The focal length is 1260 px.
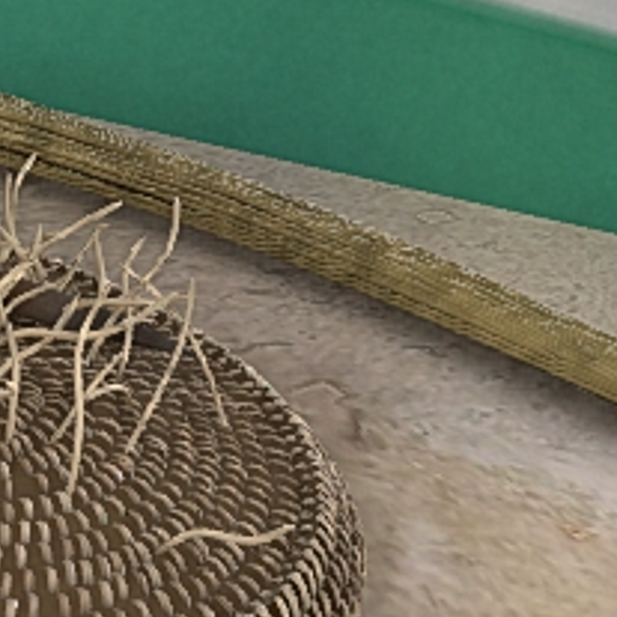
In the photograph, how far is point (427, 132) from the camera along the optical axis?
65.2cm

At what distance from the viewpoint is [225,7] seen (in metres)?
0.593

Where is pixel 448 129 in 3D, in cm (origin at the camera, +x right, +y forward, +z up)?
(7.0, 65.4, 9.0)

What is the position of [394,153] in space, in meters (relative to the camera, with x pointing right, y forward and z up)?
(0.043, 0.652, 0.078)

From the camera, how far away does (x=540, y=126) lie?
2.189ft

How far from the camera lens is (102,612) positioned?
25.4 cm

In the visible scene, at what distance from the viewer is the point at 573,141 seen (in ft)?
2.219

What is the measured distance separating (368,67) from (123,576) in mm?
406

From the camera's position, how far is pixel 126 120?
0.606m

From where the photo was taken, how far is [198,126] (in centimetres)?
61.7

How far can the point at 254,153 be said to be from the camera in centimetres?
63.1

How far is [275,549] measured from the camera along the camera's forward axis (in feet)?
0.970

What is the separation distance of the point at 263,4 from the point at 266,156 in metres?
0.076

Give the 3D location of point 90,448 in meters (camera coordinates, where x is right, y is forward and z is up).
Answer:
(-0.053, 0.303, -0.034)
